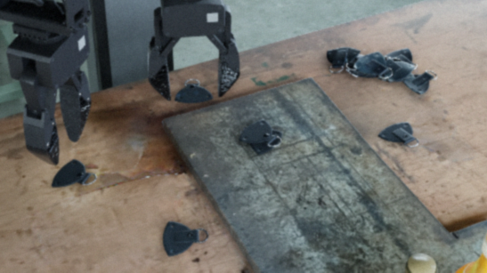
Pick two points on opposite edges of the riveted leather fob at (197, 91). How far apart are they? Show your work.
True size ≈ 4.2 cm
Endpoints: (179, 91), (209, 91)
Apparent size = 209 - 179 = 30 px
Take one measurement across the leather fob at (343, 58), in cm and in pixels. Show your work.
True size ≈ 4.1 cm
Endpoints: (330, 62), (356, 56)
Apparent size = √((356 - 330)² + (62 - 56)²) = 27 px
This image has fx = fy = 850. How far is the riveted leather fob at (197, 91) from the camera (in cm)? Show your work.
Depth = focal length · true size / apparent size = 850 · 4.2 / 30 = 119.0 cm
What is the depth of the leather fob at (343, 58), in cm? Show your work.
Depth = focal length · true size / apparent size = 850 · 4.1 / 27 = 129.1 cm
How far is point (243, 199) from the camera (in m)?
1.009
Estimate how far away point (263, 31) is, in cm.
278.8
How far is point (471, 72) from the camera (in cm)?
126.5
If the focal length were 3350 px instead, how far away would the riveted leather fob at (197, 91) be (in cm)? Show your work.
Depth = focal length · true size / apparent size = 3350 · 4.2 / 30 = 469.0 cm
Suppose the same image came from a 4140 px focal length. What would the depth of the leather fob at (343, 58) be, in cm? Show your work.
Depth = focal length · true size / apparent size = 4140 · 4.1 / 27 = 628.7 cm
